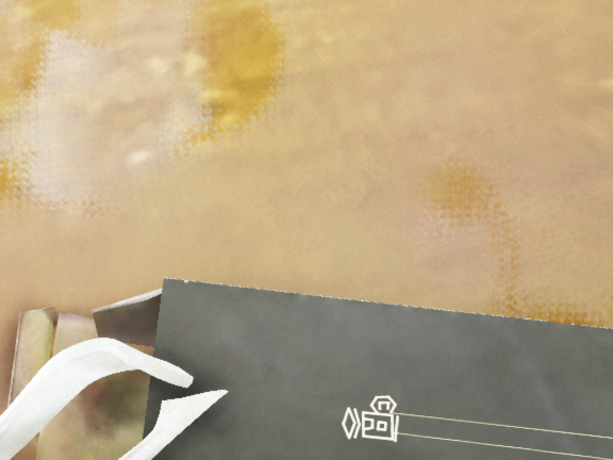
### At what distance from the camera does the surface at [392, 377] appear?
0.392 meters

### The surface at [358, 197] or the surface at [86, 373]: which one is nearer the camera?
The surface at [86, 373]

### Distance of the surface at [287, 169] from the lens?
0.494 meters

